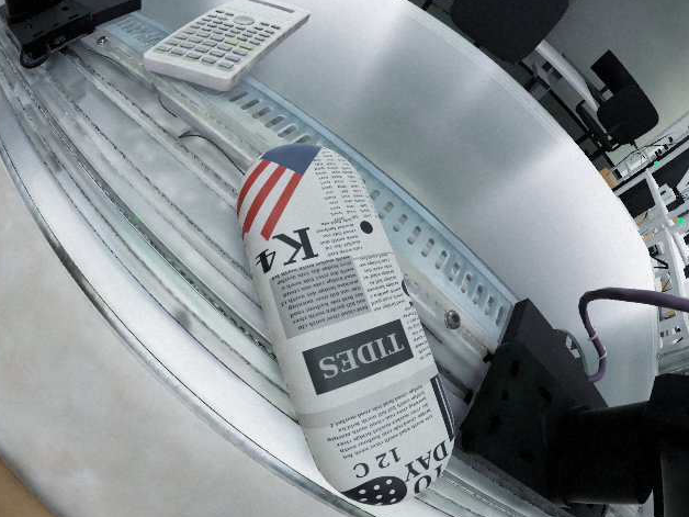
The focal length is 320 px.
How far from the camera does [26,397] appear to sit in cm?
7.8

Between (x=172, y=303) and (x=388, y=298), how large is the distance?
0.367 ft

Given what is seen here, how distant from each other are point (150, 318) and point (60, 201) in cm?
9.9

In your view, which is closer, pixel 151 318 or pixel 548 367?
pixel 151 318

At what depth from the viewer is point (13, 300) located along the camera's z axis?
0.297 feet

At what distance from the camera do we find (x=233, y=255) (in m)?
0.145

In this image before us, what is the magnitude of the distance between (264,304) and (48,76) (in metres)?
0.276

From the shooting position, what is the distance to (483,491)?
138 millimetres

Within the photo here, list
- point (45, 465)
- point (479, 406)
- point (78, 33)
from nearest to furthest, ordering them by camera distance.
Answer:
point (45, 465)
point (479, 406)
point (78, 33)

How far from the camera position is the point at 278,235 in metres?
0.117

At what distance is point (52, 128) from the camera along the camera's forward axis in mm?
146

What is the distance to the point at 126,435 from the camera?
0.094 meters

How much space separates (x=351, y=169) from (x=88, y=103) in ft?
0.613

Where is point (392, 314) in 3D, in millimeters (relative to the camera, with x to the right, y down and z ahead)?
(18, 21, 119)

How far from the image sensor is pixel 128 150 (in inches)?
5.72

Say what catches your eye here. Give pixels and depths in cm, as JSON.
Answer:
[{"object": "white calculator", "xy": [250, 36], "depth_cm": 20.3}]

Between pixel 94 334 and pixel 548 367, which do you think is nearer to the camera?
pixel 94 334

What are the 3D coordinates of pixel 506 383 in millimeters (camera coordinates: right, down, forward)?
(87, 65, 144)
